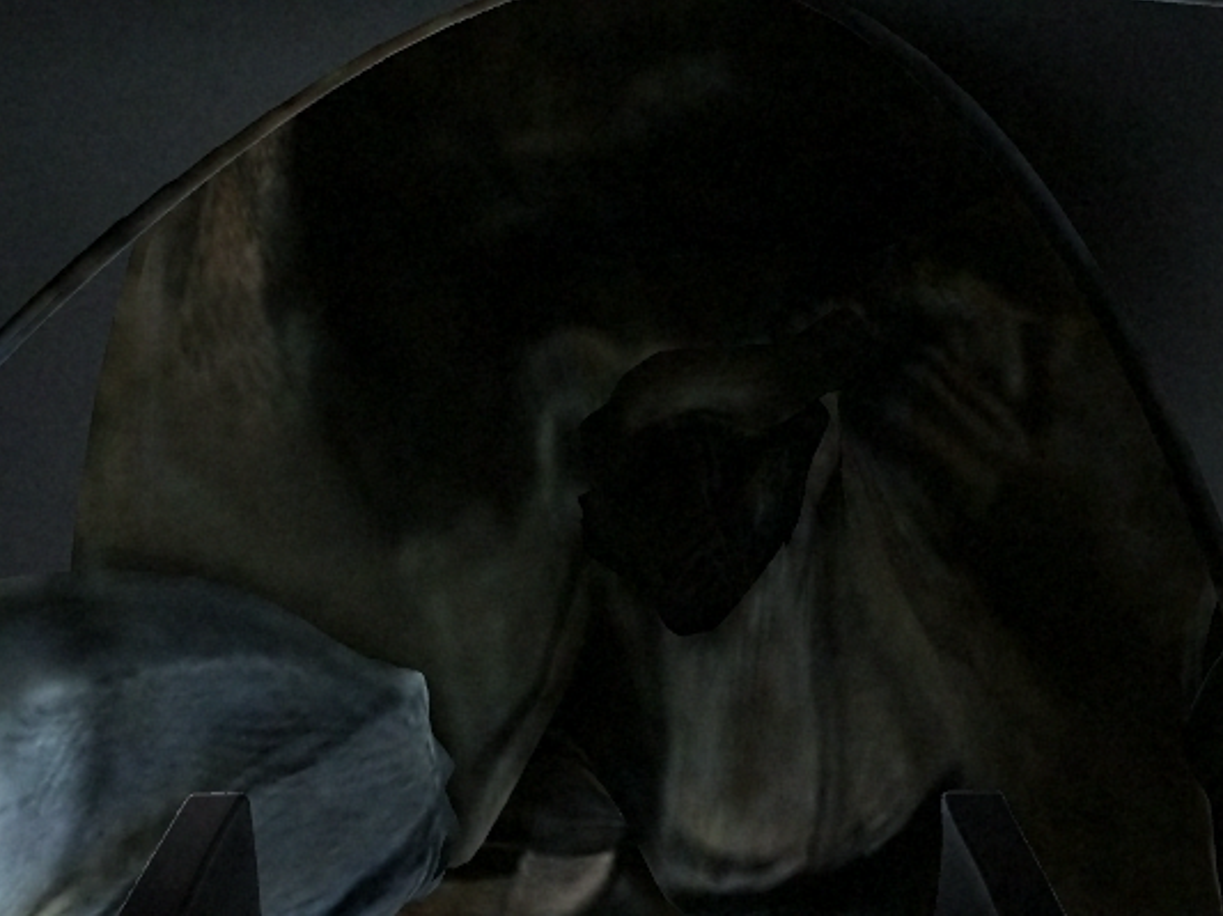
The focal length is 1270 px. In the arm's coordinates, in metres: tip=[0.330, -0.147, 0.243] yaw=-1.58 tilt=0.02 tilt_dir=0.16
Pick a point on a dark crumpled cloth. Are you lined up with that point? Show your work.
Dark crumpled cloth: pixel (739, 435)
Spot straight below the gripper: (624, 476)
Offset right in the picture ≈ 0.030 m
Offset up in the picture ≈ 0.008 m
Picture right, in the arm's axes = (cos(yaw), sin(yaw)) = (cos(-1.58), sin(-1.58)) = (-0.009, -1.000)
Picture up, in the arm's axes = (-sin(yaw), cos(yaw)) = (1.000, -0.009)
Move = offset right × picture right + offset up × picture up = 0.030 × (-0.009, -1.000) + 0.008 × (1.000, -0.009) = (0.008, -0.030) m
New position = tip + move = (0.330, -0.147) + (0.008, -0.030) = (0.338, -0.177) m
Distance to move = √(0.008² + (-0.030)²) = 0.031 m
Lined up (within 0.02 m)? 0.031 ≥ 0.02, so no
